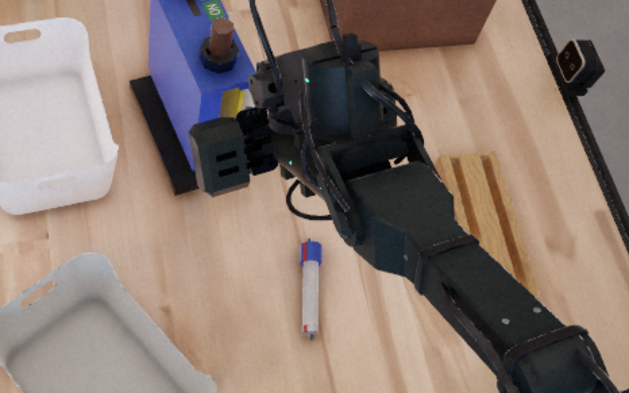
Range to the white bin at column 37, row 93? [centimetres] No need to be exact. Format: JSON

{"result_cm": 104}

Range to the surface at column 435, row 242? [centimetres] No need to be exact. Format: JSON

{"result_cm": 62}

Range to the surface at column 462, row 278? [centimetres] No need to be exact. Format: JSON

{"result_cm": 58}

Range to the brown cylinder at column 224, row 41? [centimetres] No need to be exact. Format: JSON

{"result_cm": 85}

